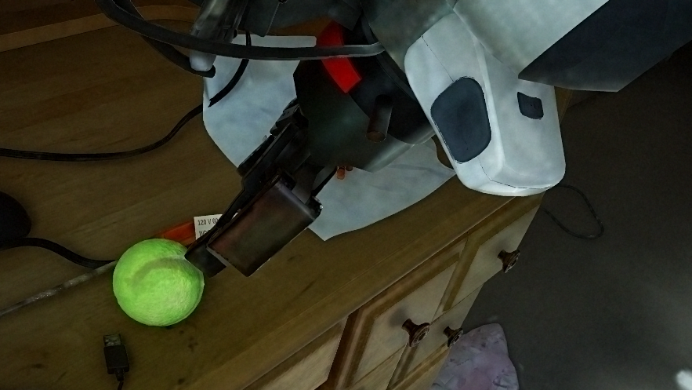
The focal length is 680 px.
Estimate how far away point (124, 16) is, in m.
0.20
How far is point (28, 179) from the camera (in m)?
0.58
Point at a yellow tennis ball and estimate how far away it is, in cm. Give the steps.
Pixel: (144, 267)
Edge pixels: (133, 245), (180, 320)
Apparent size = √((180 − 133)² + (320 − 245)²) = 89 px
True size ≈ 6.1 cm
Depth = focal length × true size ÷ apparent size = 680 × 6.1 ÷ 89 = 46.6 cm
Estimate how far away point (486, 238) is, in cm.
72.7
